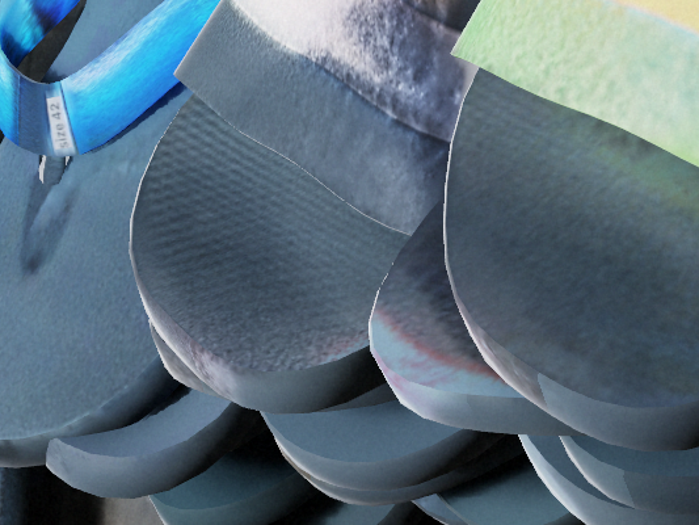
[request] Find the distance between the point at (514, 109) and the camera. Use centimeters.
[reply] 71.3
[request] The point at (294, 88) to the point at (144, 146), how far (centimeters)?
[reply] 14.0
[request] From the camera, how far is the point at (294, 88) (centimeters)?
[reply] 78.3
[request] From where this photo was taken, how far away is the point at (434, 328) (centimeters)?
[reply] 70.4
